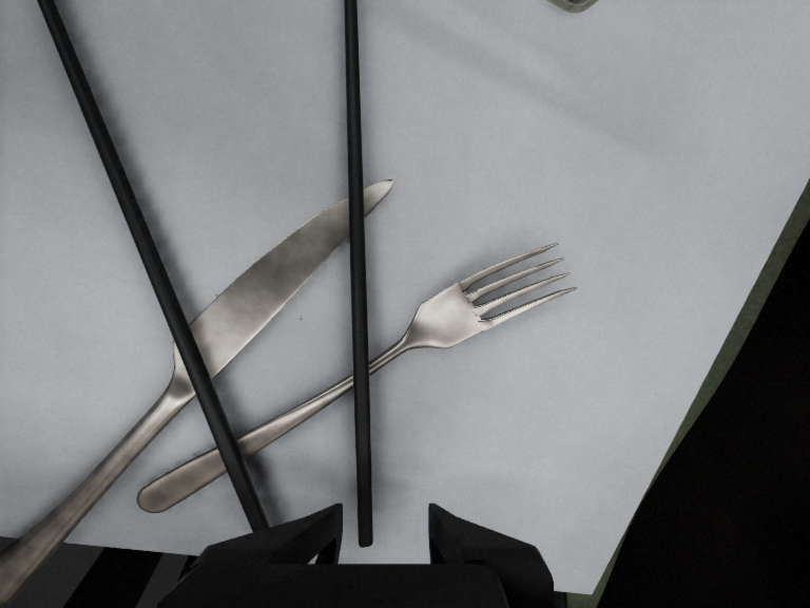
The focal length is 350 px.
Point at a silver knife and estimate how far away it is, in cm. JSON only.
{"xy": [257, 292], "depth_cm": 13.5}
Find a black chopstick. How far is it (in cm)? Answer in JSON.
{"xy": [353, 38], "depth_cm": 11.7}
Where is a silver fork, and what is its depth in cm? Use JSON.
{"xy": [431, 325], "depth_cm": 15.1}
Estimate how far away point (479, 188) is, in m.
0.144
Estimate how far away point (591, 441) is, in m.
0.187
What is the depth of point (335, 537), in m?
0.138
